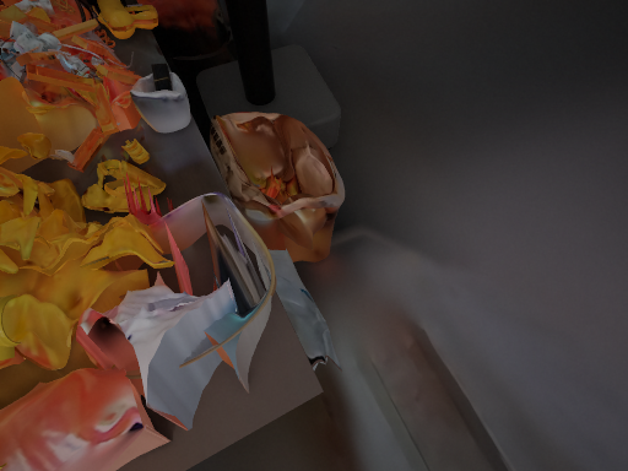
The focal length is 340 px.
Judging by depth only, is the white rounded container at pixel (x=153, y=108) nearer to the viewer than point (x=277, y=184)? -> yes
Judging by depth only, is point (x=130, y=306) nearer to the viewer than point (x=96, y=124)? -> yes
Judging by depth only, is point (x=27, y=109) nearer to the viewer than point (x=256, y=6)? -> yes
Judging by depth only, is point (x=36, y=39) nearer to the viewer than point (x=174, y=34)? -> yes
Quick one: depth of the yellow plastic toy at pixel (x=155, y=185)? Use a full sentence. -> Relative to the camera, the yellow plastic toy at pixel (x=155, y=185) sits at a depth of 0.717 metres.
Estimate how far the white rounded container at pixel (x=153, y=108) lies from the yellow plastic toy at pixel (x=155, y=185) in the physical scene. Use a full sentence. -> The Euclidean distance from the yellow plastic toy at pixel (x=155, y=185) to the white rounded container at pixel (x=153, y=108) measures 0.168 metres.
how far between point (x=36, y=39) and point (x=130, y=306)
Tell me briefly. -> Straight-line distance, point (x=36, y=39) to point (x=130, y=306): 0.599 metres.
